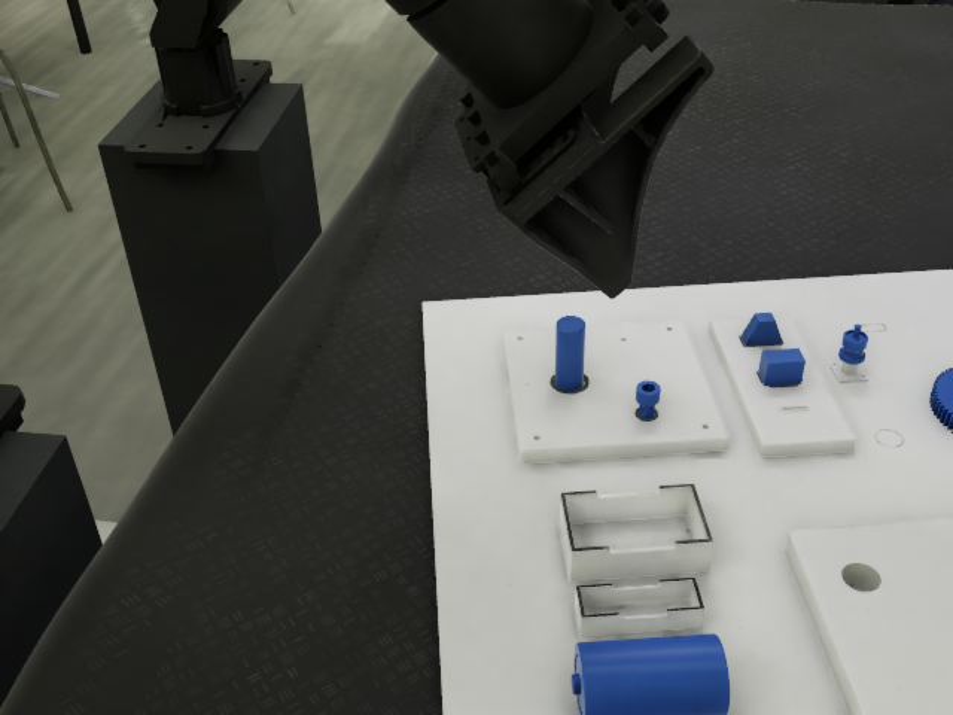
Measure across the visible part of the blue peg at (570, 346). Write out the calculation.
True span ≈ 4.4 cm
Opposite edges: (570, 316), (570, 391)
Apparent span = 391 − 316 = 75 px
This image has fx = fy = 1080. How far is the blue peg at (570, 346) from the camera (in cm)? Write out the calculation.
Distance = focal length × true span / apparent span = 1080 × 4.4 / 75 = 63.4 cm
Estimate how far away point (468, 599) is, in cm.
49.6
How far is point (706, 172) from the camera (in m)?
0.838
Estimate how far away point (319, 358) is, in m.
0.658
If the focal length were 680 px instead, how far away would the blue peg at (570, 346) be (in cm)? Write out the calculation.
Distance = focal length × true span / apparent span = 680 × 4.4 / 75 = 39.9 cm
